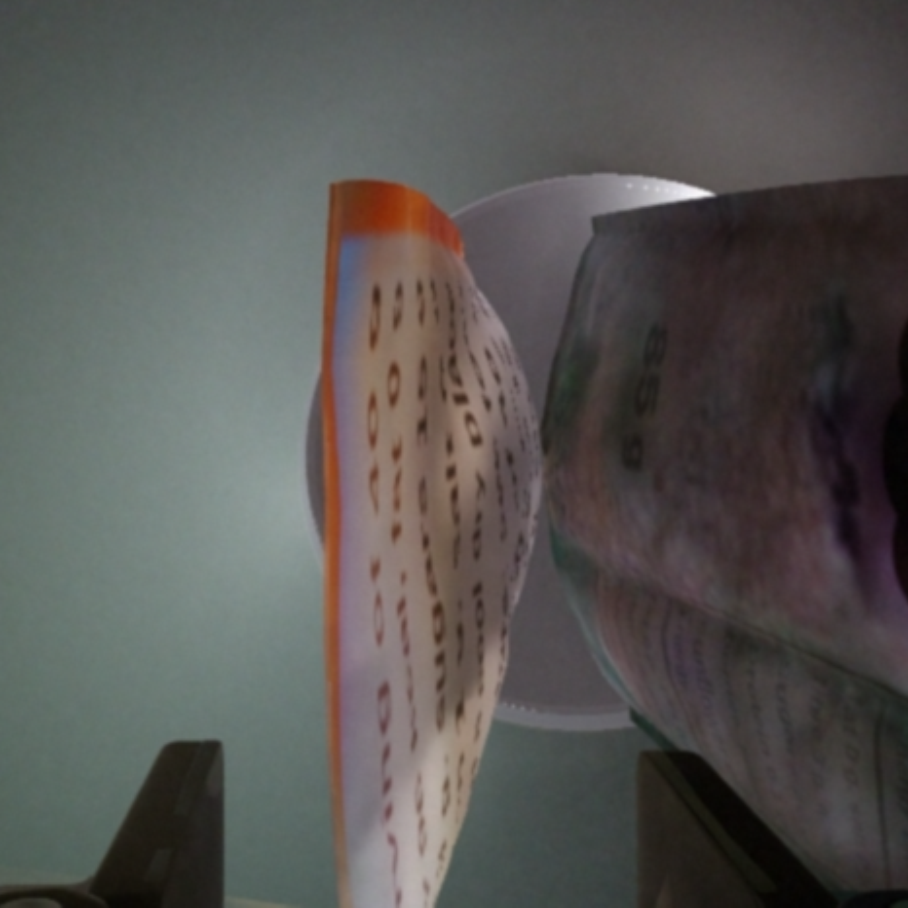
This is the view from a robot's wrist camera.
The straight-line distance between the gripper tips and the pouch seen at <400, 347> is 0.06 metres.
Pixel <616, 365> is located 0.15 metres from the end effector's fingertips.
Relative to where the gripper currently aims, pixel <375, 556> lies 0.01 metres left and 0.03 metres up.
